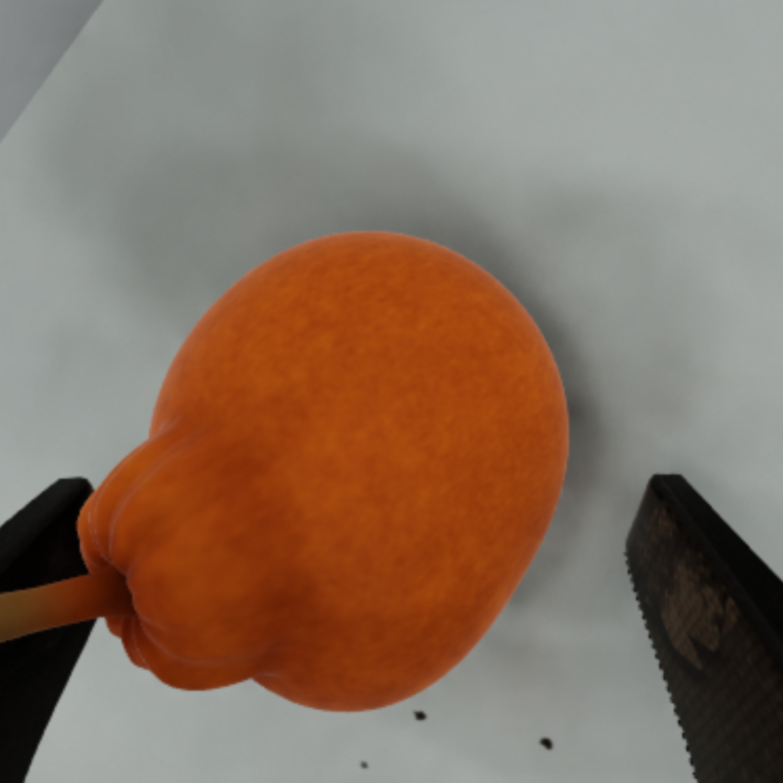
Relative to where the hand is now, is point (89,221) left or right?
Left
In which lateral direction, left or right, does point (584,525) sit relative to the gripper?
Right
find the forward offset of point (89,221) from the fingertips along the gripper's pointing direction
Answer in cm. A rough figure will do.
10 centimeters
